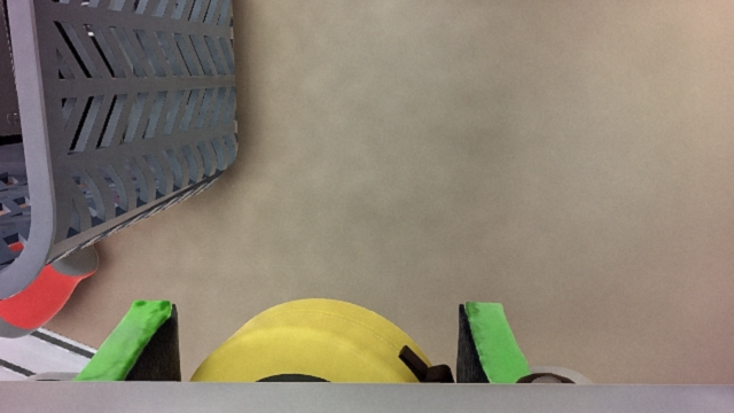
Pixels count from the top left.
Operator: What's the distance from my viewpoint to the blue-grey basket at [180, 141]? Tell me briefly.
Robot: Measured from the camera, the blue-grey basket at [180, 141] is 22.2 cm away.
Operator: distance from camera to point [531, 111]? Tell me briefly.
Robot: Measured from the camera, point [531, 111] is 25.1 cm away.
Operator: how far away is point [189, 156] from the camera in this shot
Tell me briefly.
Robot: In this image, the depth of point [189, 156] is roughly 23.2 cm.
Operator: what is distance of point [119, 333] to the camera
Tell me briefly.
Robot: From the viewpoint of this photo, point [119, 333] is 13.3 cm away.
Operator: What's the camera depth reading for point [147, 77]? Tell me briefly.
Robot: The distance from the camera to point [147, 77] is 20.1 cm.
